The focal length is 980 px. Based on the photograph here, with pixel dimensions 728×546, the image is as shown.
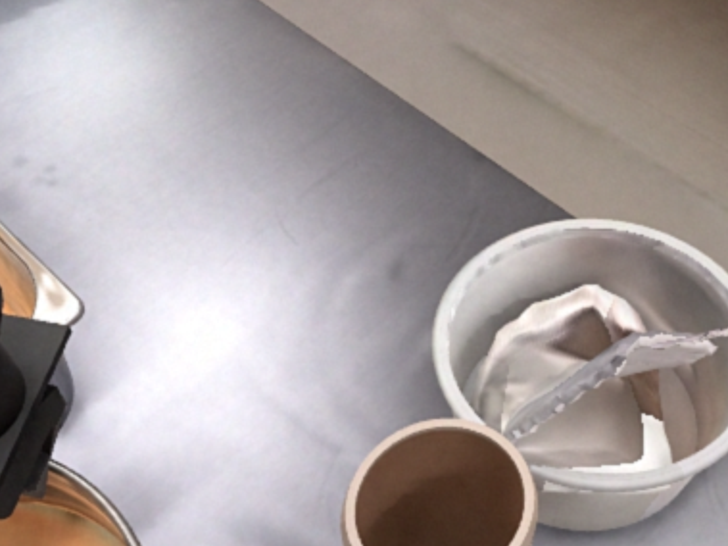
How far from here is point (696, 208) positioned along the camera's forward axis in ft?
6.656

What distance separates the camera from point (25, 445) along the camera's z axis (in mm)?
476

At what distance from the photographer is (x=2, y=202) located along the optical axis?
0.993 meters

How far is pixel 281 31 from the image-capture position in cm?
113.2

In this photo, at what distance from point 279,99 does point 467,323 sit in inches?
15.61

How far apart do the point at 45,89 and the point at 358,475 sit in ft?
2.560

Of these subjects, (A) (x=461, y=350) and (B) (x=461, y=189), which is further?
(B) (x=461, y=189)

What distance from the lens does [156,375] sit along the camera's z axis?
2.832 feet

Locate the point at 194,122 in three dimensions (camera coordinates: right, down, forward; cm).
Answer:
(-18.0, -16.1, 105.1)

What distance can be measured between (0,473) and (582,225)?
494 millimetres

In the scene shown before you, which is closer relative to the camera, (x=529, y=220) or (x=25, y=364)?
(x=25, y=364)

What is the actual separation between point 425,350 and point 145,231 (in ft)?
1.003

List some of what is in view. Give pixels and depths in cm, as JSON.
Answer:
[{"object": "crumpled bag", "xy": [567, 360], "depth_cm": 73.6}]

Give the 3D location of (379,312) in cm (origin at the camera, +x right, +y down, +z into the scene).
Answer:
(1.4, 3.6, 89.5)

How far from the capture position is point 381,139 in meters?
1.024

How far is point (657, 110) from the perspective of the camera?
220.0 centimetres

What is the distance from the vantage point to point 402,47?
7.743 feet

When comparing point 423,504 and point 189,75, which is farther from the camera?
point 189,75
